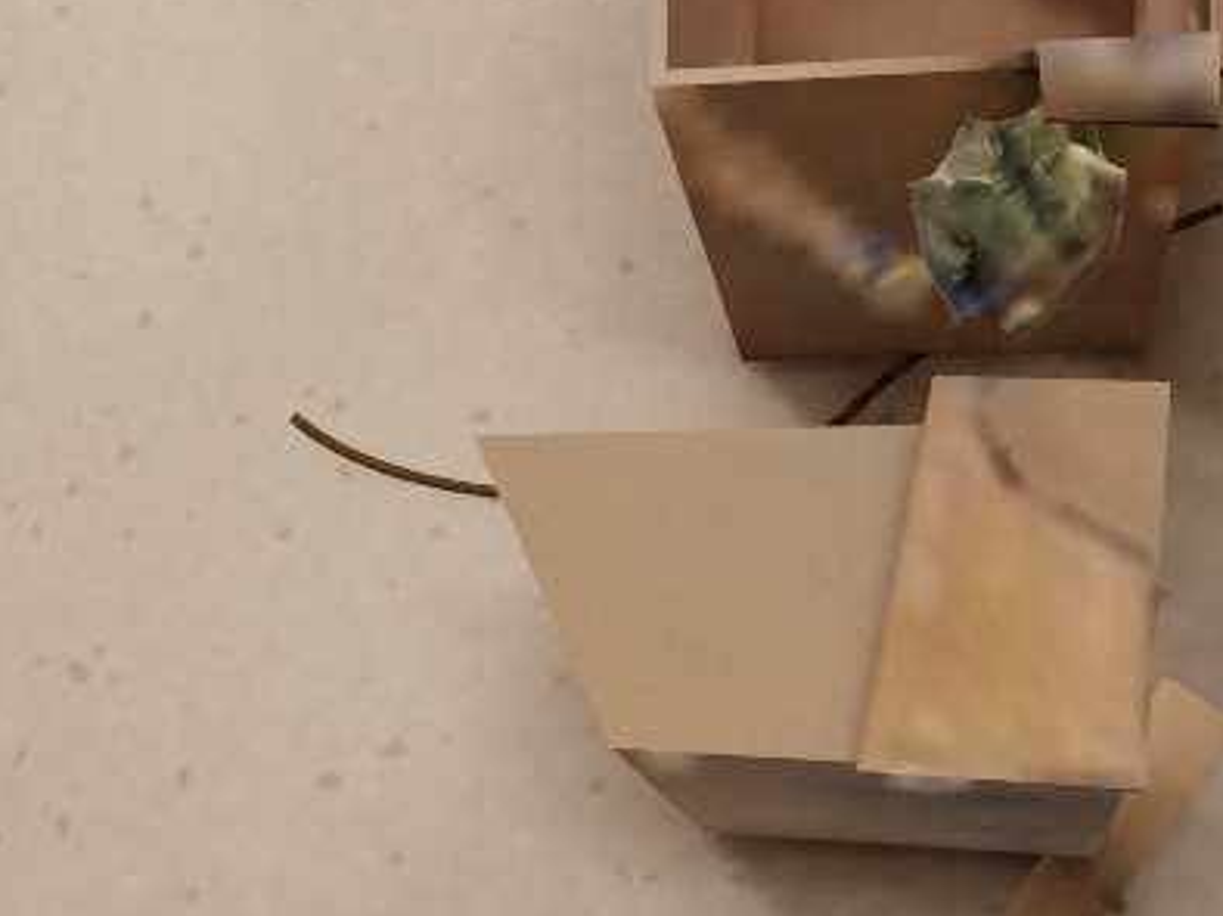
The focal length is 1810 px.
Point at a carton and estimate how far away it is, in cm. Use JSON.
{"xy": [935, 718], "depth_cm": 69.3}
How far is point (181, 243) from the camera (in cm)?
109.3
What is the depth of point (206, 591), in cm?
103.1
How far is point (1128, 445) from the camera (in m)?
0.712
